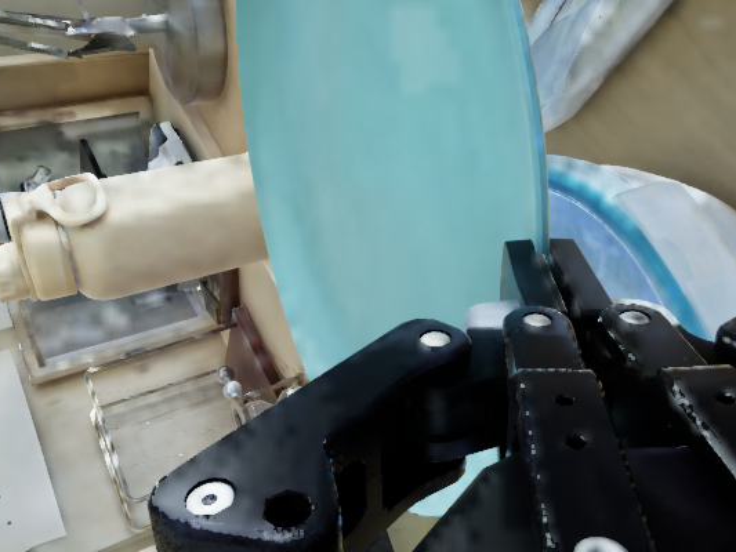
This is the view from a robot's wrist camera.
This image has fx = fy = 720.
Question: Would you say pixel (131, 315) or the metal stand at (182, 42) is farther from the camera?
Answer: Pixel (131, 315).

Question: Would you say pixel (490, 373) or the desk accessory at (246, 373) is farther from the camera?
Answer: The desk accessory at (246, 373).

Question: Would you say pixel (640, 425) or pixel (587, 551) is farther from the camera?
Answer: Pixel (640, 425).

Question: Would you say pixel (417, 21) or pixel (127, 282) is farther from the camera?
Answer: Pixel (127, 282).

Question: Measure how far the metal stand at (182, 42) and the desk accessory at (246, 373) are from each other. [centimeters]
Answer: About 36.4 centimeters.

